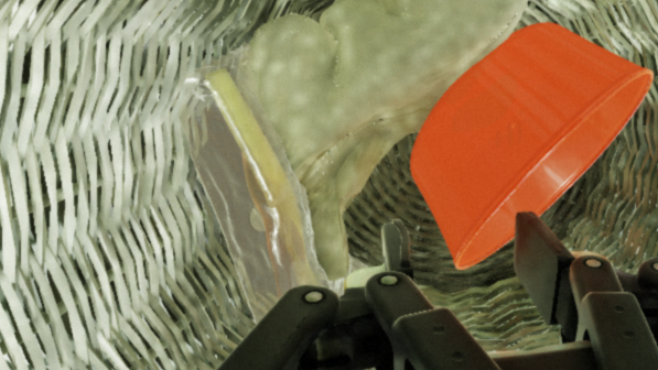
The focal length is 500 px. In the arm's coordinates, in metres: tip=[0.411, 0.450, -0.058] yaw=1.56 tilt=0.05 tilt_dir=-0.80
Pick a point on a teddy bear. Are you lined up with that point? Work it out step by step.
Teddy bear: at (322, 79)
Going straight down, the gripper lands at: (450, 220)
Gap right in the picture ≈ -0.046 m
Gap up in the picture ≈ 0.052 m
Picture right, in the arm's axes = (cos(yaw), sin(yaw)) = (cos(1.56), sin(1.56)) = (0.011, 1.000)
Picture up, in the arm's axes = (-sin(yaw), cos(yaw)) = (-1.000, 0.011)
Move = gap right × picture right + gap up × picture up = -0.046 × (0.011, 1.000) + 0.052 × (-1.000, 0.011) = (-0.053, -0.045) m
New position = tip + move = (0.411, 0.450) + (-0.053, -0.045) = (0.358, 0.405) m
Distance to move = √((-0.053)² + (-0.045)²) = 0.070 m
Lined up (within 0.02 m)? 0.070 ≥ 0.02, so no
